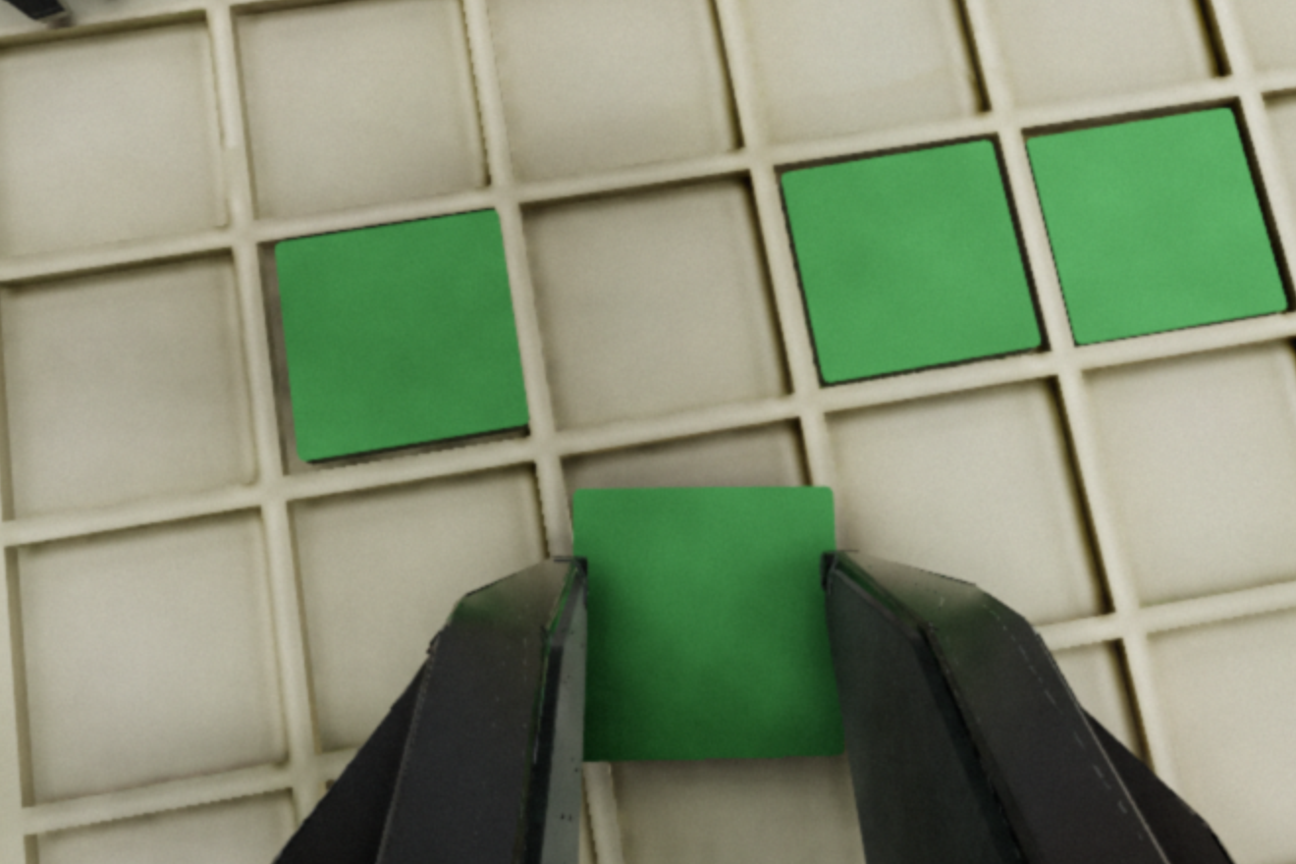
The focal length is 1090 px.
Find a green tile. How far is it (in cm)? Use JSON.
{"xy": [1173, 264], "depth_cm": 12.2}
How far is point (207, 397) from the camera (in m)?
0.119
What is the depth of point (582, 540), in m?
0.101
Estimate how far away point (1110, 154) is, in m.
0.125
